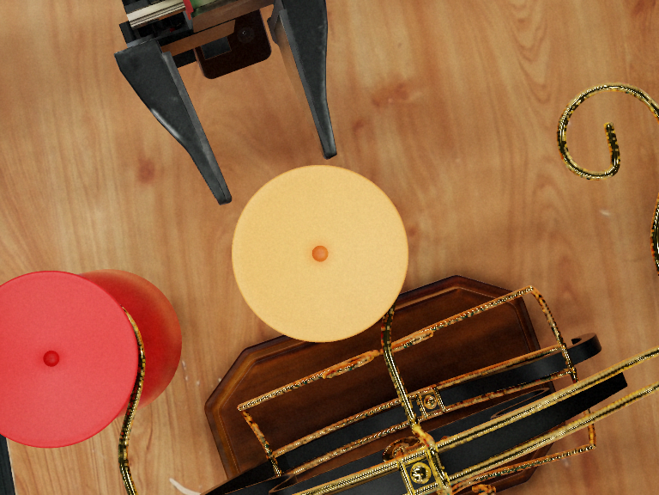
the orange wine glass located at (329,280) distance from lens (centimetres) = 52.6
measured depth of the spot at pixel (299,161) (centimetres) = 79.9
closer to camera (the wine glass rack located at (399,407) vs the spot at pixel (15,289)) = spot at pixel (15,289)
lens-to-spot at pixel (547,307) distance (centimetres) = 69.7
the spot at pixel (429,68) z-depth (centimetres) = 80.9
